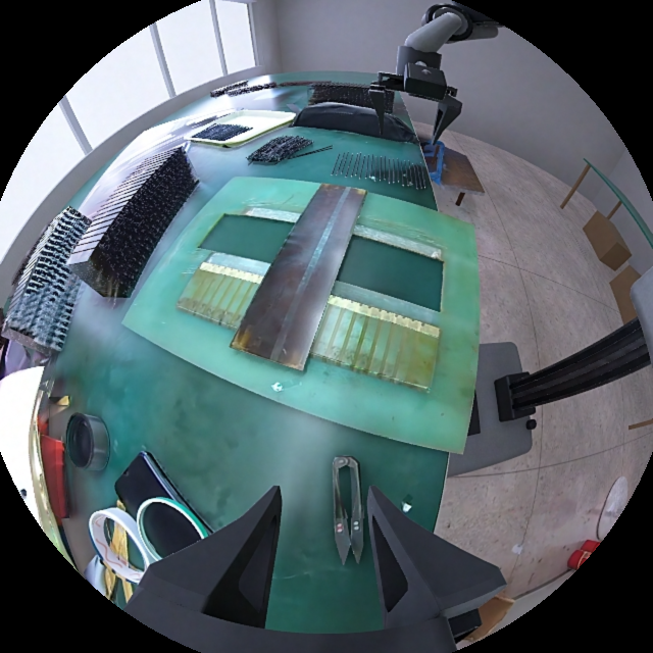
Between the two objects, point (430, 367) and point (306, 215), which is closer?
point (430, 367)

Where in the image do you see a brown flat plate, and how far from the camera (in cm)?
[295, 282], 22.9 cm

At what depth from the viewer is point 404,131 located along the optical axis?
1.297 feet

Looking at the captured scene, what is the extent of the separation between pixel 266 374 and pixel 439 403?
152 millimetres

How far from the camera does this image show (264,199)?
0.996 feet

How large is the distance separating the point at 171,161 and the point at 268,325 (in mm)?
331

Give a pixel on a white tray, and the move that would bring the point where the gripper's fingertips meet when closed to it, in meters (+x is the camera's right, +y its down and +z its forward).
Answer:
(270, 120), offset (-0.153, -0.649, 0.385)

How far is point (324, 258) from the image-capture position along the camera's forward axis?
0.795ft

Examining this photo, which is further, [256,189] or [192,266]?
[256,189]

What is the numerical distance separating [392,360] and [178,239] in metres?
0.316

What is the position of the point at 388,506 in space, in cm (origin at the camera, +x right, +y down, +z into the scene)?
(2.4, 6.9, 7.2)

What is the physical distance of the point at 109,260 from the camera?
20.1cm

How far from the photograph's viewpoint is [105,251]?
0.192m

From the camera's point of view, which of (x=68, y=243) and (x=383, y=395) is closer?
(x=383, y=395)

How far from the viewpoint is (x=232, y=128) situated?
1.473 ft

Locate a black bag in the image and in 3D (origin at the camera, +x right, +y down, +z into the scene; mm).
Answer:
[354, 120], at (63, -459, 398)

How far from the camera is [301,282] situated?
0.229 metres

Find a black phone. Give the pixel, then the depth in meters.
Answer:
(155, 484), 0.147 meters

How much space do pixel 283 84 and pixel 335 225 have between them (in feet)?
4.313

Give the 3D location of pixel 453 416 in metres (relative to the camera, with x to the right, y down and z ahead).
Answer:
(0.111, 0.079, 0.180)

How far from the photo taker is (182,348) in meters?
0.211

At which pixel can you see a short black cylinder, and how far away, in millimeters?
(91, 454), 136 millimeters

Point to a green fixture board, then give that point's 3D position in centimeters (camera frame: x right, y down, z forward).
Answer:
(410, 360), at (7.3, 3.0, 19.9)
